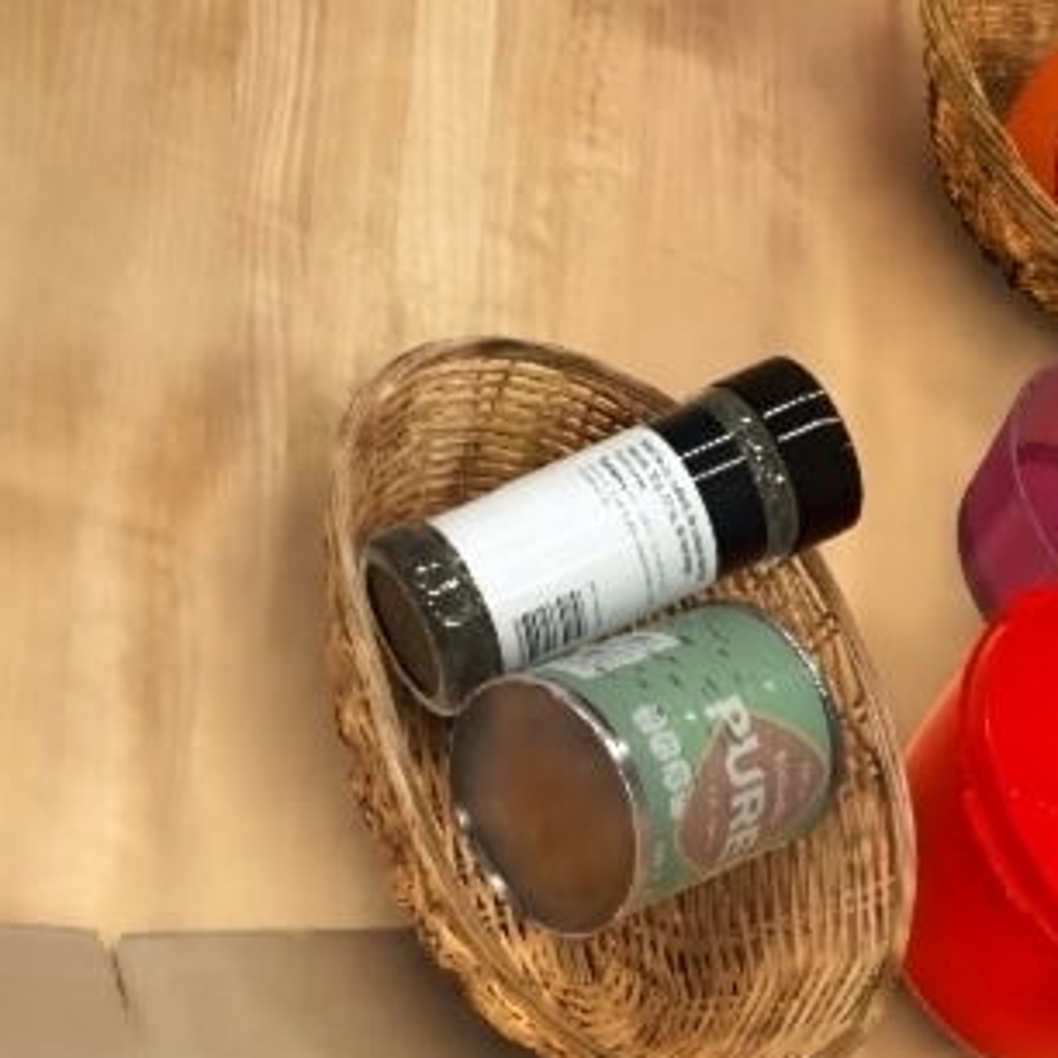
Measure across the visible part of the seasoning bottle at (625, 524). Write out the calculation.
Physical size ≈ 11.2 cm
Edge pixels: (381, 639), (780, 453)
Apparent size = sqrt((780 - 381)^2 + (639 - 453)^2) = 440 px
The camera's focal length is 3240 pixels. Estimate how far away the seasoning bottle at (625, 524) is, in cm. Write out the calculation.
Distance from the camera = focal length * physical size / apparent size = 3240 * 11.2 / 440 = 82.5 cm
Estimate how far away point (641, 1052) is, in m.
0.83
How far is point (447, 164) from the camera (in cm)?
95.3
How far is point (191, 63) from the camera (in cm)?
90.9
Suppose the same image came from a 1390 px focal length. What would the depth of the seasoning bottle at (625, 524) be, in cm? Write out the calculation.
Distance from the camera = focal length * physical size / apparent size = 1390 * 11.2 / 440 = 35.4 cm
